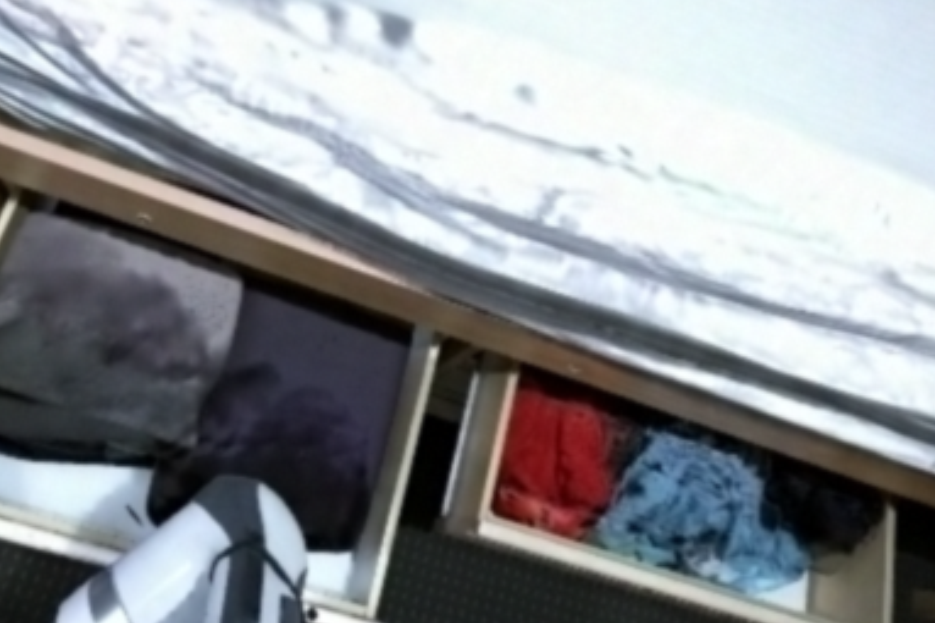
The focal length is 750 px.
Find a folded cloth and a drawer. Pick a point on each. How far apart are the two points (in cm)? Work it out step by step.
Folded cloth: at (140, 377), depth ≈ 95.1 cm
Drawer: at (858, 612), depth ≈ 105.9 cm
Offset across the image ≈ 103.6 cm
Depth offset = 105.9 − 95.1 = 10.8 cm
Distance = √(offset across the image² + depth offset²) = √(103.6² + 10.8²) = 104.2 cm
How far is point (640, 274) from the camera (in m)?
0.650
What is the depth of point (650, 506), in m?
1.043
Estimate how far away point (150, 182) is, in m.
0.754
